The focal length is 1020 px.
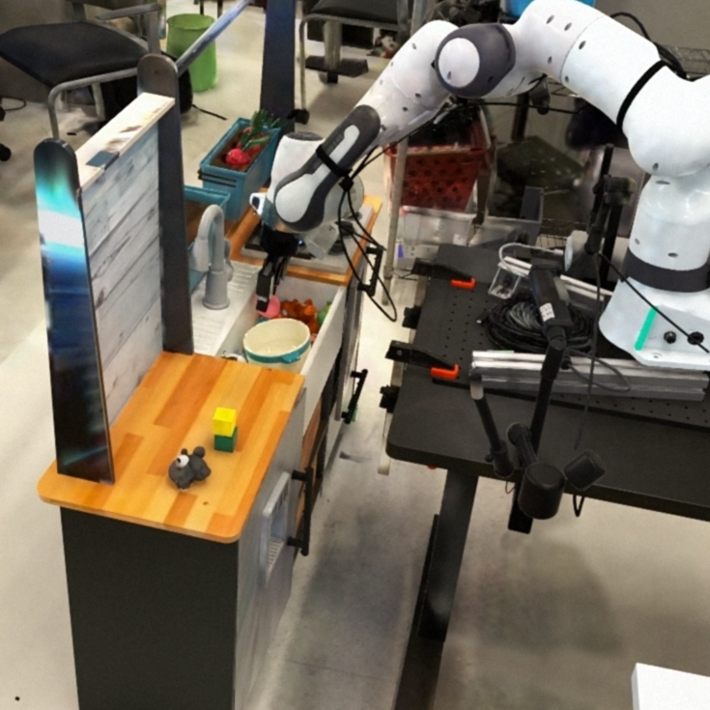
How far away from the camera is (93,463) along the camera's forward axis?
144.0 cm

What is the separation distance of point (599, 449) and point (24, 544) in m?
1.275

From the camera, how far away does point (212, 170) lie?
1976 mm

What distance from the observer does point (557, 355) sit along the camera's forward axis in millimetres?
1219

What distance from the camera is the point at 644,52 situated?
1.354 metres

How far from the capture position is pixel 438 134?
9.489 ft

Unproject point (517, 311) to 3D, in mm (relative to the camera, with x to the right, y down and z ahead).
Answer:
(254, -69, 1598)

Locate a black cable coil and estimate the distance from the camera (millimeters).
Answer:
(536,335), 1552 millimeters

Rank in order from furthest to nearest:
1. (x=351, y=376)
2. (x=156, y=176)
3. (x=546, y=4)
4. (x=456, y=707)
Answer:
(x=351, y=376), (x=456, y=707), (x=156, y=176), (x=546, y=4)

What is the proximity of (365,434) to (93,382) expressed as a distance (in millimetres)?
1221

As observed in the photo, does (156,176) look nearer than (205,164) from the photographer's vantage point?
Yes

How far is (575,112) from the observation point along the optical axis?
1.558 metres

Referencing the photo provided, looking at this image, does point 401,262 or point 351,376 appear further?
point 401,262

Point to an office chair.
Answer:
(70, 62)

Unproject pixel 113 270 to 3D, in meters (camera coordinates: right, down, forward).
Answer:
(-0.347, -0.121, 1.446)

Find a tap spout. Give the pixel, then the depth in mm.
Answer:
(199, 264), 1705 mm

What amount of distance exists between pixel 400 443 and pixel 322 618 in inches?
30.49

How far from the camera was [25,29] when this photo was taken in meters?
3.347

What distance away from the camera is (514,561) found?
2202 millimetres

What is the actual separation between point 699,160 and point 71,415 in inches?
35.33

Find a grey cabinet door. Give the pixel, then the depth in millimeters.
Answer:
(273, 511), 1618 millimeters
